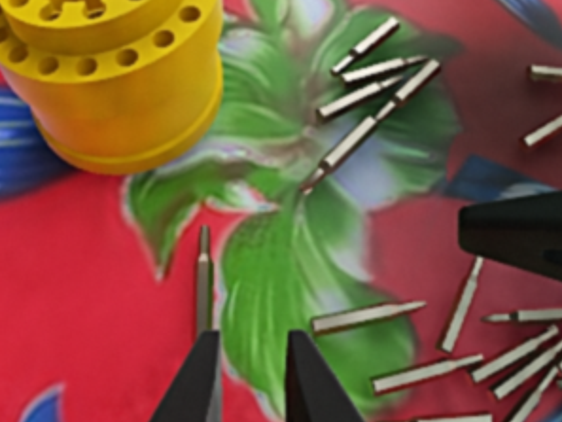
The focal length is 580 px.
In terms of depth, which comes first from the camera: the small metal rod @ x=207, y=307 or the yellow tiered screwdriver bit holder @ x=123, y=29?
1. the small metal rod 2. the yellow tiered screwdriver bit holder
2. the yellow tiered screwdriver bit holder
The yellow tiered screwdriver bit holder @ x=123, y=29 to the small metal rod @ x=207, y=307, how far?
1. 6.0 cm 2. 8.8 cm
1. 6.0 cm
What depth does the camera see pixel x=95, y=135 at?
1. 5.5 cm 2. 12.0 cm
2. 12.0 cm
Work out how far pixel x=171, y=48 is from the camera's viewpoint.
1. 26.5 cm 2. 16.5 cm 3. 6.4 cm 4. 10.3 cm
4. 10.3 cm
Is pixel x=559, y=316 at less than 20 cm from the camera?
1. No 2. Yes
2. Yes
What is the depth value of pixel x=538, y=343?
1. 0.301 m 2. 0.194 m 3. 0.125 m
3. 0.125 m
